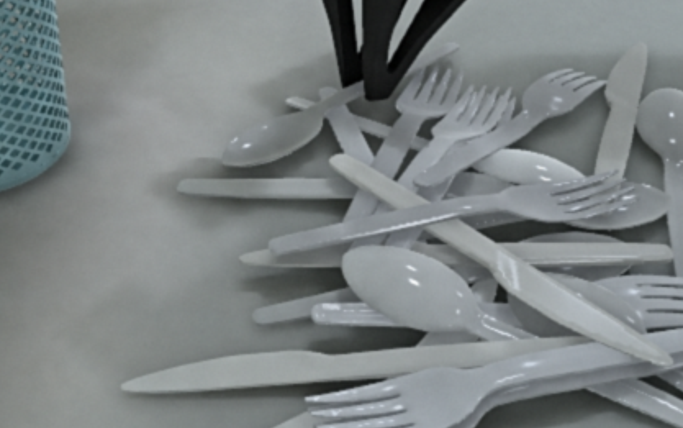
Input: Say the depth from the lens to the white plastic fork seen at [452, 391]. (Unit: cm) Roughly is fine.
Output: That's 38 centimeters.
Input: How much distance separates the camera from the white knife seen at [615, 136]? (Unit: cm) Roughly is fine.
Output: Somewhere near 51 centimeters.
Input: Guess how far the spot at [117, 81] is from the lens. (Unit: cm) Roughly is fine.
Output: Estimated at 57 centimeters.
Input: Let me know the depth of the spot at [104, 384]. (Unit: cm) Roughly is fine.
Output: Approximately 40 centimeters.
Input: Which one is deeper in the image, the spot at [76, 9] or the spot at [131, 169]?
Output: That would be the spot at [76, 9].
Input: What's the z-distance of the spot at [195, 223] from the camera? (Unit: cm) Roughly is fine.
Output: Maybe 48 centimeters.
